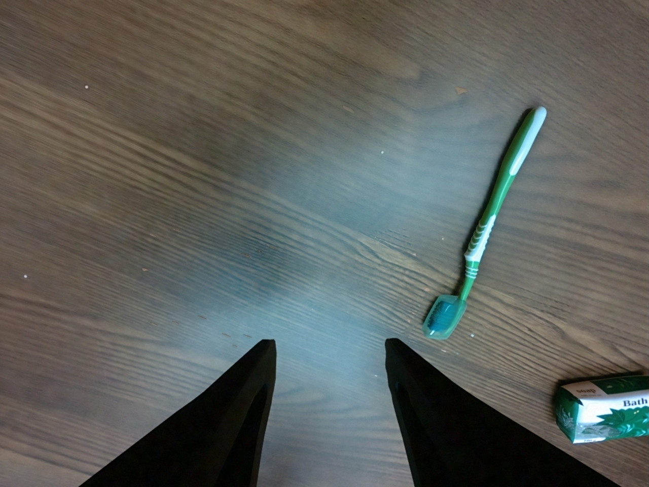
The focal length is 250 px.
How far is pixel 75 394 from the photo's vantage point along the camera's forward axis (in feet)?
0.791

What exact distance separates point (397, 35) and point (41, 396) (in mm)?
433

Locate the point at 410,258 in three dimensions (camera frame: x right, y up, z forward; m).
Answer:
(0.072, -0.013, 0.212)

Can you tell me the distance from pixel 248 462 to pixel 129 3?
0.826 ft

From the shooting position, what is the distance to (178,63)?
169 mm

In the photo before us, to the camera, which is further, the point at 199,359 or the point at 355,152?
the point at 199,359

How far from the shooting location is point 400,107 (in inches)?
7.07

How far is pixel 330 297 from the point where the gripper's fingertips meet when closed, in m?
0.122

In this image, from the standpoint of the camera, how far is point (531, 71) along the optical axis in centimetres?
17.5

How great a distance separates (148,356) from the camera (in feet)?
0.760

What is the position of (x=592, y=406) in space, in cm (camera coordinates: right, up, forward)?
(24.3, -14.7, 22.8)

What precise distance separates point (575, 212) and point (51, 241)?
0.420m

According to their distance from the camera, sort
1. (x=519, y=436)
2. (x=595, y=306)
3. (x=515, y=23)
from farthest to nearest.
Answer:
(x=595, y=306)
(x=515, y=23)
(x=519, y=436)

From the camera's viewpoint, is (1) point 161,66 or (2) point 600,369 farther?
(2) point 600,369

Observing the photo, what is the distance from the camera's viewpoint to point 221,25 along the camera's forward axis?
0.163 m

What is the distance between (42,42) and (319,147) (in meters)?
0.190

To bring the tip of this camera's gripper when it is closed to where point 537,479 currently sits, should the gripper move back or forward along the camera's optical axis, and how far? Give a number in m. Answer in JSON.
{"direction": "back", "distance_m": 0.061}

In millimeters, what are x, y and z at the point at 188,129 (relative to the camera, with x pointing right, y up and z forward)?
(-97, 81, 180)

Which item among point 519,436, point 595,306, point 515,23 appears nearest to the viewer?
point 519,436

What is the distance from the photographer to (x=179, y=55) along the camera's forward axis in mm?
167

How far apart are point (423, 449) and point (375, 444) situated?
0.251m

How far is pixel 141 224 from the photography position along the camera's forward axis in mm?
198

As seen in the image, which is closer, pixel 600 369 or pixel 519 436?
pixel 519 436

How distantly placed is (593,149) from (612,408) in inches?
9.05

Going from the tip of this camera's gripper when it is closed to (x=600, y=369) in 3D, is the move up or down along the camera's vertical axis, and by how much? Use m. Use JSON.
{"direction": "down", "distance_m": 0.082}

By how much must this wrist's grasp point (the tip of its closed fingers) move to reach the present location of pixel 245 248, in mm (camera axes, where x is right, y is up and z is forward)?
(-66, 38, 108)

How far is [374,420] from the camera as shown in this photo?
0.852 ft
